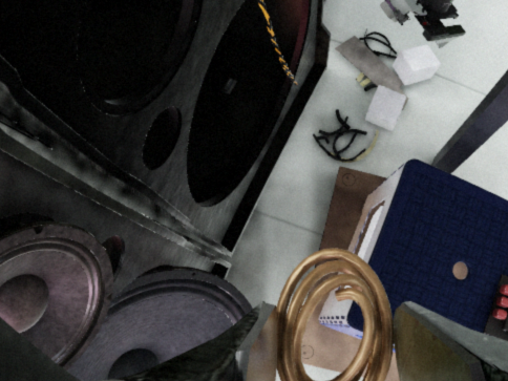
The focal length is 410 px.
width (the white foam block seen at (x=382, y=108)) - 6.8 centimeters
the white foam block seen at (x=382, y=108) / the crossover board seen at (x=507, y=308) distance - 52.9 centimeters
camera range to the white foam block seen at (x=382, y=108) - 86.8 centimeters
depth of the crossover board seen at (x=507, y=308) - 50.6 centimeters
